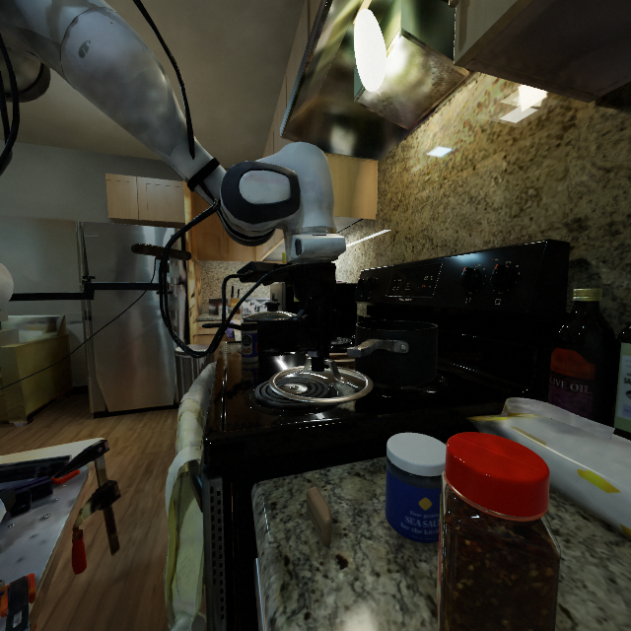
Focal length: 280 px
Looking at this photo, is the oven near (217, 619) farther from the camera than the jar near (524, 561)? Yes.
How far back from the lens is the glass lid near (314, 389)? 0.43m.
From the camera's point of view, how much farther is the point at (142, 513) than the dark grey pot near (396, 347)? 0.88m.
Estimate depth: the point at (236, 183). 0.38m.
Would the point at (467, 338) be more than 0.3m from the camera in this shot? Yes.
